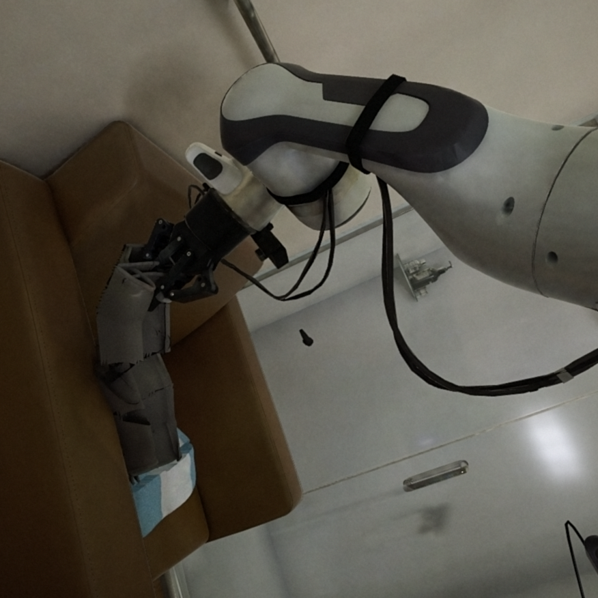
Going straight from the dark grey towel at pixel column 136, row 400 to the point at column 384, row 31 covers 0.73 meters.
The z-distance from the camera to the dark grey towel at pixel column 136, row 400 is 0.61 meters.
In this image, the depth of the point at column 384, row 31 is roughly 0.77 meters.
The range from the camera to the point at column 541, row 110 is 1.26 meters.
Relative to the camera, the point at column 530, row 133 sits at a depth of 0.28 meters.
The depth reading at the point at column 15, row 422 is 0.55 meters.
